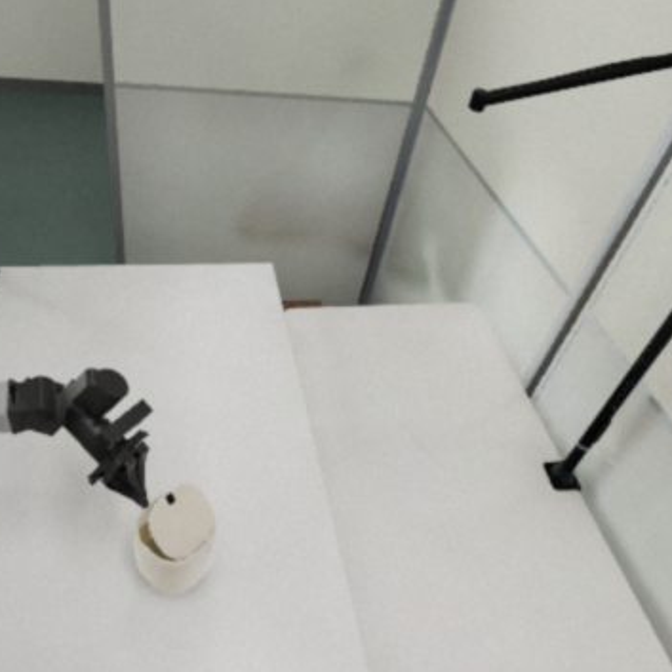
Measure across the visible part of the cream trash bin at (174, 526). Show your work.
Real size ≈ 16.2 cm
Edge pixels: (139, 565), (213, 515)
Size in the image = √((213 - 139)² + (565 - 515)²) = 89 px
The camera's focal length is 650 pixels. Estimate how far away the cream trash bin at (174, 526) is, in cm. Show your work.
Distance from the camera = focal length × real size / size in the image = 650 × 16.2 / 89 = 118.3 cm
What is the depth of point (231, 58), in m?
1.96
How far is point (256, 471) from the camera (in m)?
1.41
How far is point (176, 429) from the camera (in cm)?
145.2
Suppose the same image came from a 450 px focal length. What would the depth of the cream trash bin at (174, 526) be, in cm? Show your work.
Distance from the camera = focal length × real size / size in the image = 450 × 16.2 / 89 = 81.9 cm
